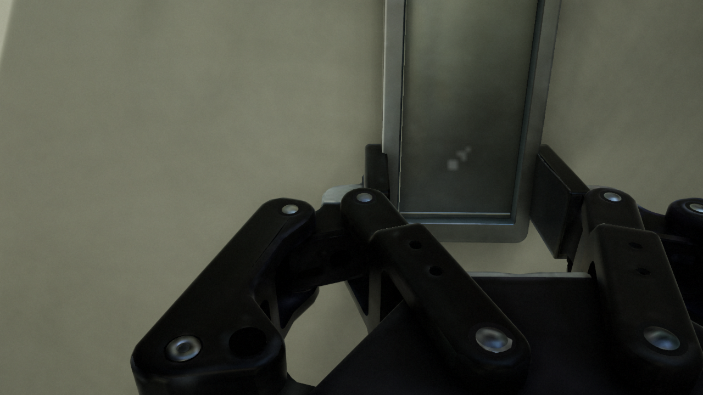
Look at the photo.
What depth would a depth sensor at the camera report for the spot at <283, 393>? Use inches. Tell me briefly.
3.2 inches, roughly.
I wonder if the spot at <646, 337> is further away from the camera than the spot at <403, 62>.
No
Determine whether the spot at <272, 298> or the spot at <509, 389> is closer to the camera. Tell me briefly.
That would be the spot at <509, 389>.
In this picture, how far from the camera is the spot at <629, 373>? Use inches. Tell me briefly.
2.9 inches or so.
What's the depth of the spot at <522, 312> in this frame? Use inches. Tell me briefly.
3.5 inches or so.
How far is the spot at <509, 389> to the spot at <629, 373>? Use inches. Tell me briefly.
Roughly 0.7 inches in a straight line.
